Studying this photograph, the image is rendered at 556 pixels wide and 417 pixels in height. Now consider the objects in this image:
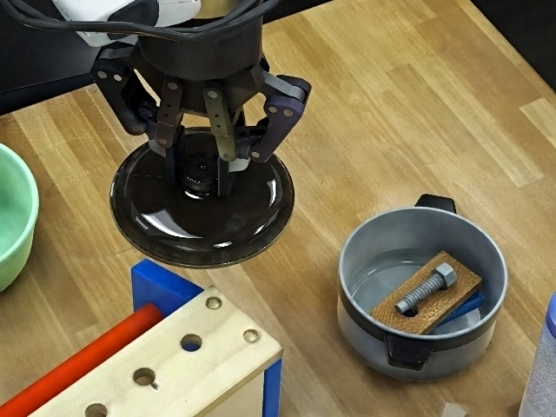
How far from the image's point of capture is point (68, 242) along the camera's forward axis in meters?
1.219

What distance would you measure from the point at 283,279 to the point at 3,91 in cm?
30.9

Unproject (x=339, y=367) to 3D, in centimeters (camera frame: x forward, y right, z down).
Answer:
(115.1, 4.6, 11.8)

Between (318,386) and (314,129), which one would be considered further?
(314,129)

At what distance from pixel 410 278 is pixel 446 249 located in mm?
46

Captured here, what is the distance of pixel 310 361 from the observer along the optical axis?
1.153m

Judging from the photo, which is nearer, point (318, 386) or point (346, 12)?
point (318, 386)

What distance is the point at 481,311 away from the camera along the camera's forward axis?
1185mm

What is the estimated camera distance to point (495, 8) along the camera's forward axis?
2.554 meters

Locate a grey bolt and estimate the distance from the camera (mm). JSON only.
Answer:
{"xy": [440, 275], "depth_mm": 1158}

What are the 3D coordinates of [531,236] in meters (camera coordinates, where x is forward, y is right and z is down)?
(1.240, 0.203, 0.023)

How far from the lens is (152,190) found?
1024 mm

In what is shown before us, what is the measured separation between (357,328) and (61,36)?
42.2 cm

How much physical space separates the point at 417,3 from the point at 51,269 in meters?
0.441

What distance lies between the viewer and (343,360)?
1.155 m

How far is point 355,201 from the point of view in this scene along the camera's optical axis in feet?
4.129

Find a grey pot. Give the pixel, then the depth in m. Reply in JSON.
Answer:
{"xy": [402, 235], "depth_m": 1.195}

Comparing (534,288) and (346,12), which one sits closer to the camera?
(534,288)

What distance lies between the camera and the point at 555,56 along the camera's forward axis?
97.77 inches
